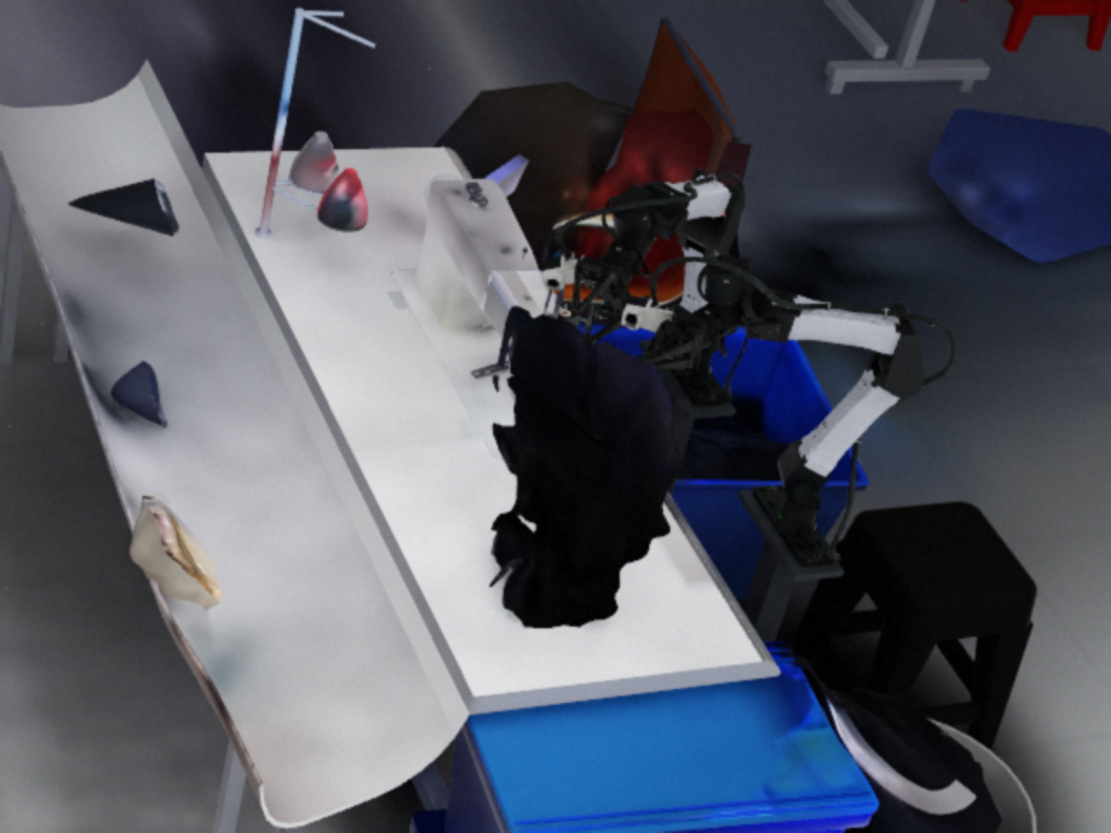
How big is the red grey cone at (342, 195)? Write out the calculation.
Actual span ≈ 10.1 cm
Opposite edges: (342, 172), (342, 228)
Span in the image = 228 - 172 = 56 px
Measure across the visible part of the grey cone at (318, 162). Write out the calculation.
Actual span ≈ 9.4 cm
Opposite edges: (301, 187), (332, 145)
Span in the image = sqrt((332 - 301)^2 + (187 - 145)^2) = 52 px
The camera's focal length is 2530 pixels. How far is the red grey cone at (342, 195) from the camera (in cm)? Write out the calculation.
Distance from the camera = focal length * actual span / span in the image = 2530 * 10.1 / 56 = 456.3 cm
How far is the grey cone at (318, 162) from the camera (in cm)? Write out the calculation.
Distance from the camera = focal length * actual span / span in the image = 2530 * 9.4 / 52 = 457.3 cm
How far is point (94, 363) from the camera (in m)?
4.48
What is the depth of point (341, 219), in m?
4.53
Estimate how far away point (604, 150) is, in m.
5.63
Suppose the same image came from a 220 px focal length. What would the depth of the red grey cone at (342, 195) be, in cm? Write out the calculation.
Distance from the camera = focal length * actual span / span in the image = 220 * 10.1 / 56 = 39.7 cm
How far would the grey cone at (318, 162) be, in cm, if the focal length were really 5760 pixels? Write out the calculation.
Distance from the camera = focal length * actual span / span in the image = 5760 * 9.4 / 52 = 1041.2 cm
